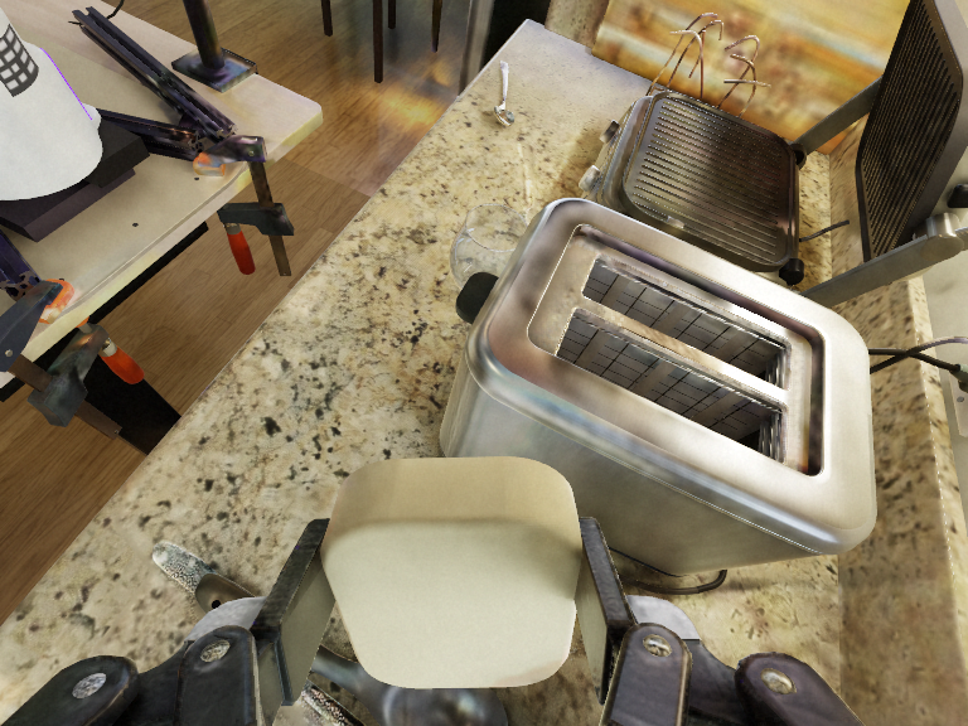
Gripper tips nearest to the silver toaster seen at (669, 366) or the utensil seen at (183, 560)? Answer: the silver toaster
